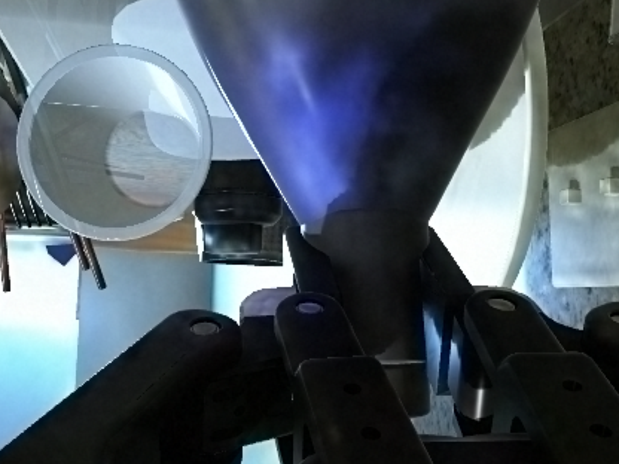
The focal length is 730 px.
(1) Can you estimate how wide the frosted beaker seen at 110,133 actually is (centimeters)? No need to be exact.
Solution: 8
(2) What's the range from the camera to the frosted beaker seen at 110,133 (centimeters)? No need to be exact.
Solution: 37
